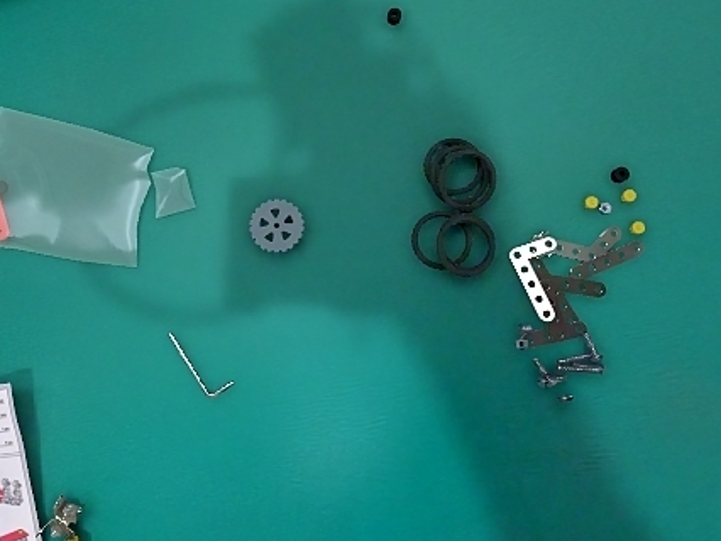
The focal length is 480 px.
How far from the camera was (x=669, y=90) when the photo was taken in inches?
13.52

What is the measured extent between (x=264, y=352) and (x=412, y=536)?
14.0 centimetres

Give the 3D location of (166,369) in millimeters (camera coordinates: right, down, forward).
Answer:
(-124, 63, 286)

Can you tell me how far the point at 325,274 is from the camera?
304mm

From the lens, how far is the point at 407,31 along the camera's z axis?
33.6cm

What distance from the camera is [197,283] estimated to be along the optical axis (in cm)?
29.6

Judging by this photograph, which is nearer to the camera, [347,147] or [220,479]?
[220,479]

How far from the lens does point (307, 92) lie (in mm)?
323

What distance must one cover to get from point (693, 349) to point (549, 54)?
206 mm

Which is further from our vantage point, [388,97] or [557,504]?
[388,97]

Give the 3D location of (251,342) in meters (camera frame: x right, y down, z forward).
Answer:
(-0.071, 0.046, 0.293)

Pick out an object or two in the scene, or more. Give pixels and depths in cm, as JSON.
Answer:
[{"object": "grey gear disc", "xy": [256, 218], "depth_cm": 30.1}, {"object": "small clear bag", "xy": [168, 195], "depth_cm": 29.9}, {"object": "large clear bag", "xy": [44, 191], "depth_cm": 29.1}]

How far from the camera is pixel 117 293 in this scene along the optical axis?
291 millimetres

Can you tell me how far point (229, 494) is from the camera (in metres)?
0.28

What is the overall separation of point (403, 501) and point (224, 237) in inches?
7.74

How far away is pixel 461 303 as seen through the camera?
30.9 centimetres

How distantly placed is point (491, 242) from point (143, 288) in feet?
0.72

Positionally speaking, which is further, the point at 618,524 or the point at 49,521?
the point at 618,524
